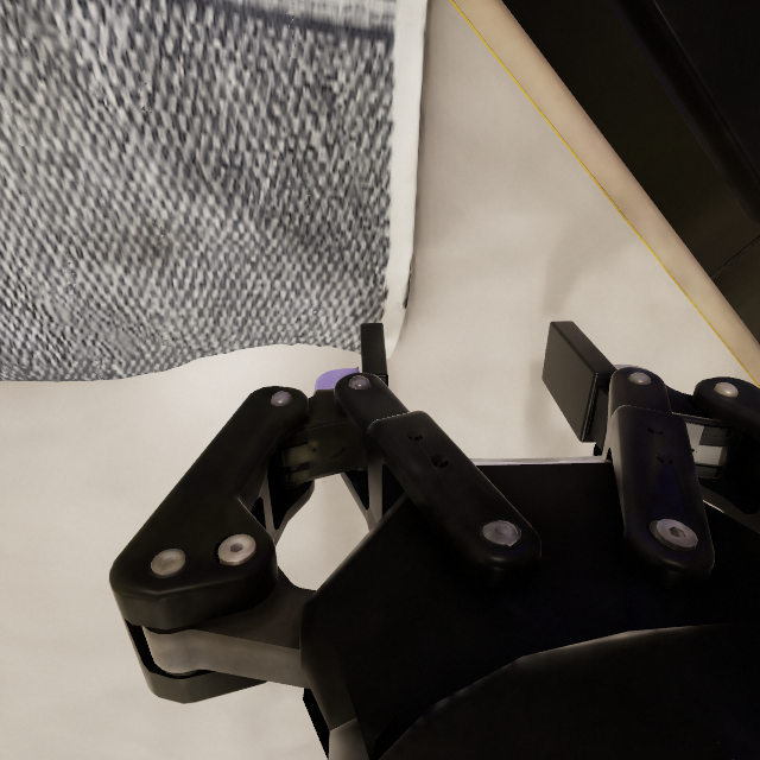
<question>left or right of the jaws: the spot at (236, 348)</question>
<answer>Hmm, left.</answer>
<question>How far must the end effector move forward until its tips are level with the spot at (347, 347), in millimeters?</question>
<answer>14 mm from the fingertips.</answer>
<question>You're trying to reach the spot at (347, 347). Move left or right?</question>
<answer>I'd say left.</answer>
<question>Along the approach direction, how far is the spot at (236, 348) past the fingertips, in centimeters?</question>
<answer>About 1.1 cm.</answer>
